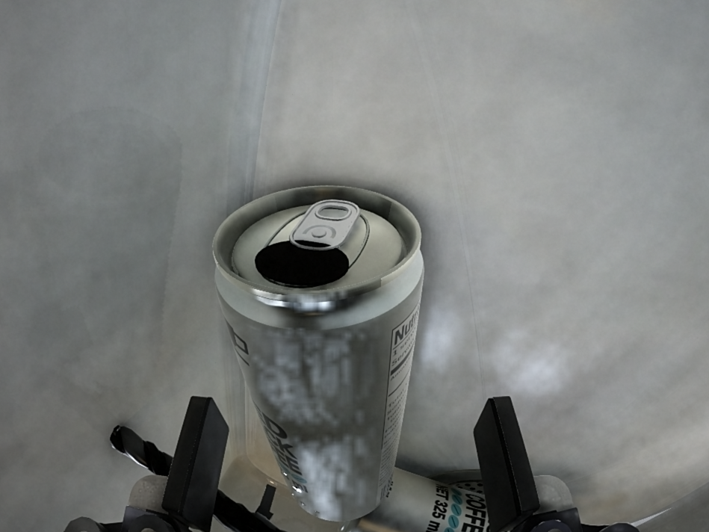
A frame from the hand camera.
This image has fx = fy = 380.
Distance of the silver can at <288, 306> from the lens?
approx. 80 mm
Distance of the surface at <299, 125> from the lens?
approx. 113 mm
Distance of the surface at <524, 306> from the lens?
approx. 125 mm
Distance of the surface at <521, 527> from the lens?
approx. 72 mm
